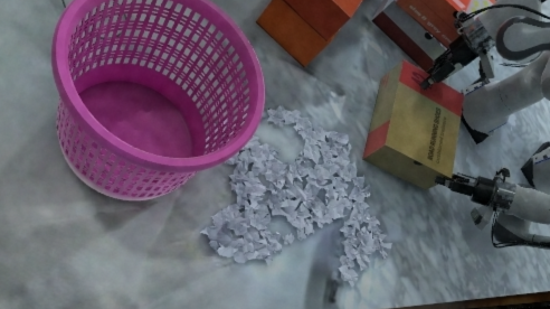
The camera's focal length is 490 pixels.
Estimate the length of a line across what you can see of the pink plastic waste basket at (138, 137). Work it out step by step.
Actual size ~ 32.2 cm
Edge pixels: (59, 94), (263, 77)
Apparent size = sqrt((263 - 59)**2 + (94 - 77)**2) = 205 px
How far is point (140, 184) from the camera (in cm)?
87.7
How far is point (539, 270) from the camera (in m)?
1.679
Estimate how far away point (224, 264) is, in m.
1.093
